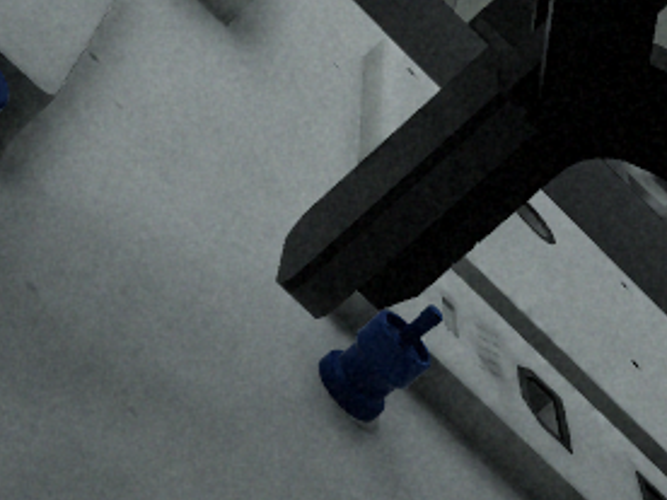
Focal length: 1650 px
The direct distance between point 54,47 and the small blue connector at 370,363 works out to 7.3 centimetres.
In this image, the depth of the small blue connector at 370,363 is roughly 27.3 centimetres.
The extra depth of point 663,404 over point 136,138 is 12.4 centimetres.
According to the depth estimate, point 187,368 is 24.2 centimetres from the camera.
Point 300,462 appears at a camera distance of 24.9 centimetres.
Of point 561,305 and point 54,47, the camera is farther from point 561,305.
